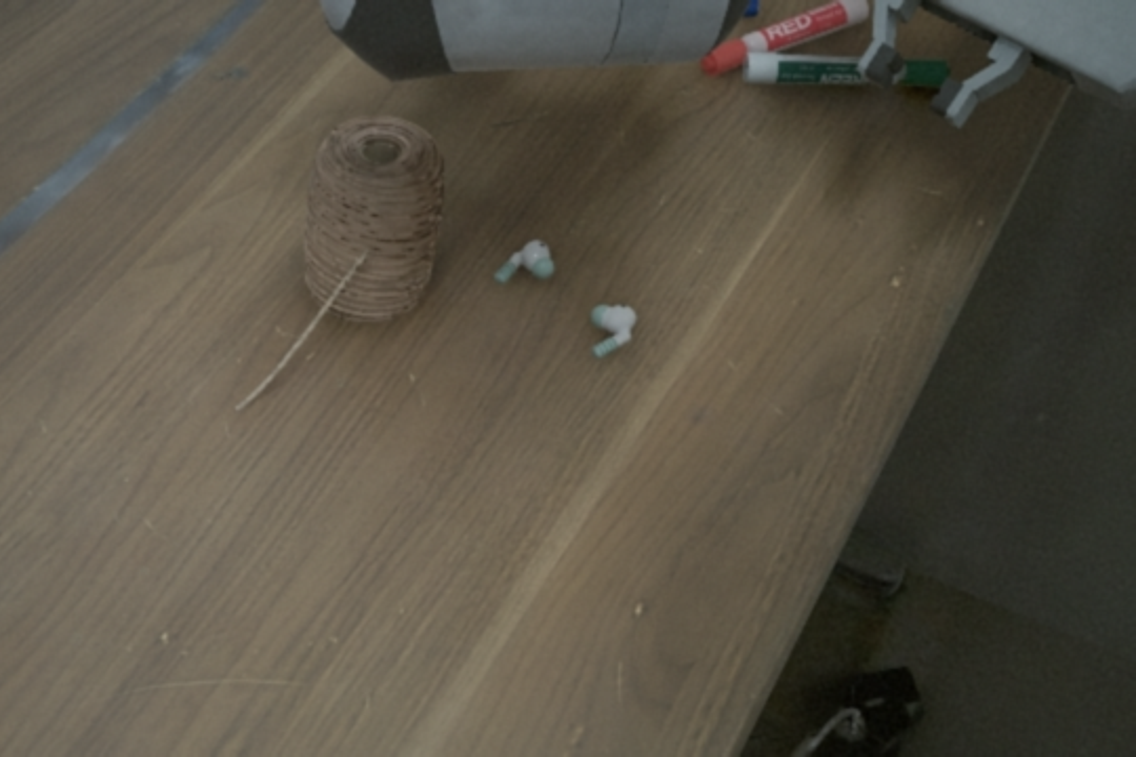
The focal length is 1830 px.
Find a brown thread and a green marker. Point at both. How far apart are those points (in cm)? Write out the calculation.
Brown thread: pixel (383, 276), depth: about 92.6 cm
Green marker: pixel (796, 66), depth: about 110.2 cm
Difference across the image: about 27.6 cm
Depth difference = 110.2 - 92.6 = 17.6 cm
Straight-line distance = sqrt(difference across the image^2 + depth difference^2) = sqrt(27.6^2 + 17.6^2) = 32.7 cm
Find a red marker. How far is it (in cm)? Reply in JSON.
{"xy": [834, 15], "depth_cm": 114.3}
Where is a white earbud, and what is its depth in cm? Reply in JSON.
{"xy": [602, 318], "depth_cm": 94.5}
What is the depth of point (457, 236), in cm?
100.1
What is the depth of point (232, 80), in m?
1.095
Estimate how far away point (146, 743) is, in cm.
76.3
